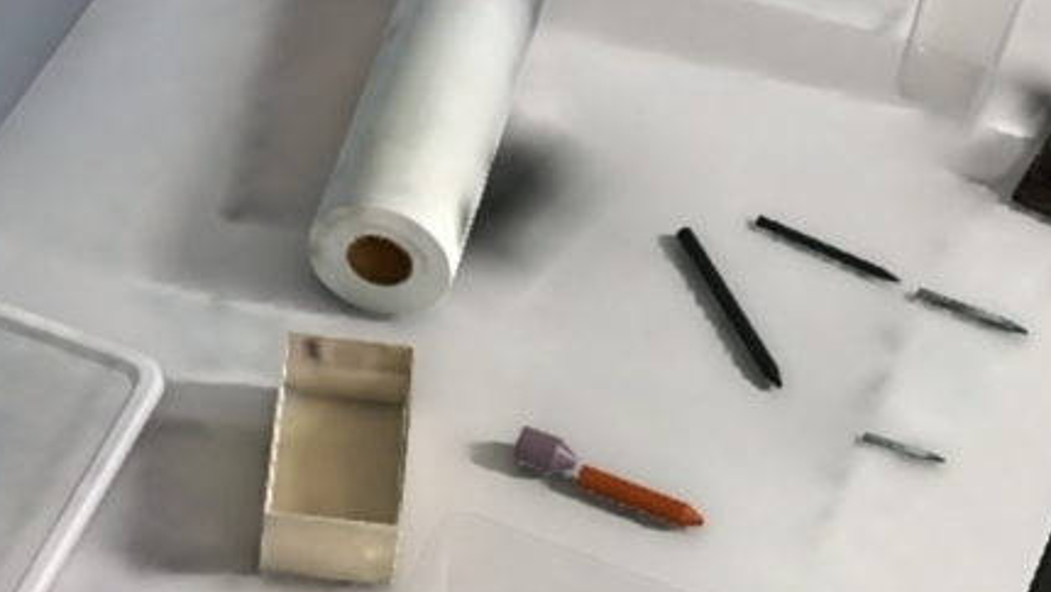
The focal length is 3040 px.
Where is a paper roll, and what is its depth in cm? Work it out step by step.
Pixel: (409, 106)
Edges: (366, 83), (503, 130)
Span in pixels = sqrt((503 - 366)^2 + (130 - 83)^2) = 145 px
Real span ≈ 9.7 cm
Distance from the camera = focal length * real span / span in pixels = 3040 * 9.7 / 145 = 203.4 cm
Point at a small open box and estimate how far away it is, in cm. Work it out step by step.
Pixel: (326, 407)
Edges: (271, 450), (405, 465)
Span in pixels = sqrt((405 - 271)^2 + (465 - 450)^2) = 135 px
Real span ≈ 8.6 cm
Distance from the camera = focal length * real span / span in pixels = 3040 * 8.6 / 135 = 193.7 cm
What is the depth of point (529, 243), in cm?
207.3
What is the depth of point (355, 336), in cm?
201.2
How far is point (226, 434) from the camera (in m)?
1.955
